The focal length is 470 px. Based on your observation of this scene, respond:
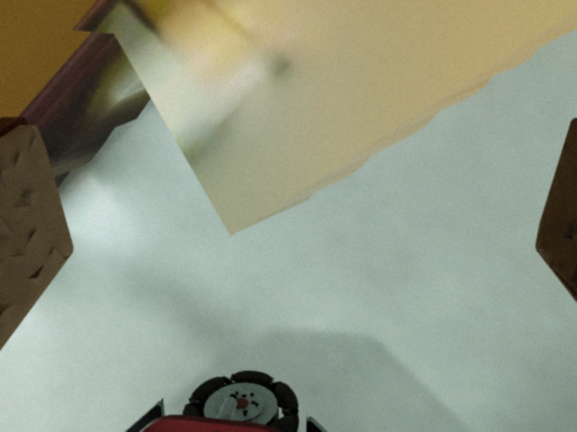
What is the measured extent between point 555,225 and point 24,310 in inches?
3.03

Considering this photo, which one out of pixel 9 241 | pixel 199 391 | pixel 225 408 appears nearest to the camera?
pixel 9 241

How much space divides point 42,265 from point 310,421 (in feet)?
2.40

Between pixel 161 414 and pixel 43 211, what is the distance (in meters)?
0.79

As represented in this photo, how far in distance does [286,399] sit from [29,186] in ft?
2.67

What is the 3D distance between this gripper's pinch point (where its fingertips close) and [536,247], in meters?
0.04

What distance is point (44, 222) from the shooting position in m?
0.07

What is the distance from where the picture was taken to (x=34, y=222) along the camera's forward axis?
0.219 feet

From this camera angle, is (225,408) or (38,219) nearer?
(38,219)

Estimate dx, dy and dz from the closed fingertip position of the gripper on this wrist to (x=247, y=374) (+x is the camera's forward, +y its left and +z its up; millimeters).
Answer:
(805, 79, -302)

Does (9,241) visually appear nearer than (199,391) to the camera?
Yes

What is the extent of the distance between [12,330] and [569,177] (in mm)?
79

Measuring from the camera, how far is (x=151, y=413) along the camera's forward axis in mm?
773

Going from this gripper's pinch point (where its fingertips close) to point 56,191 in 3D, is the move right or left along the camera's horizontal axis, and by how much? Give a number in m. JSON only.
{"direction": "left", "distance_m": 0.038}

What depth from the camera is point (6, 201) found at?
0.06 metres

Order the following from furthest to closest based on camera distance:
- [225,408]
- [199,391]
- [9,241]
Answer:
[199,391], [225,408], [9,241]

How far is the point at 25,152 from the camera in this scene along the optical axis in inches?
2.54

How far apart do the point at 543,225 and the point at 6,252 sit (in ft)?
0.25

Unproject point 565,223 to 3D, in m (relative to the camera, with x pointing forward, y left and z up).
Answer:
(0.067, -0.039, -0.001)

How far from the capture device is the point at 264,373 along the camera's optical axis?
88.2 cm

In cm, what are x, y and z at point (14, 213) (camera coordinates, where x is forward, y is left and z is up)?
(6.2, 3.6, 0.0)

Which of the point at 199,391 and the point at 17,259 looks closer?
the point at 17,259

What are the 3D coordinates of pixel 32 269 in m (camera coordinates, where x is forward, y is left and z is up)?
(0.066, 0.036, -0.008)

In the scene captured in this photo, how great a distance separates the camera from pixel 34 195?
6.6 centimetres

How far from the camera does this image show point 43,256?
2.72 inches

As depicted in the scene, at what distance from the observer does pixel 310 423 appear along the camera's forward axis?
28.63 inches
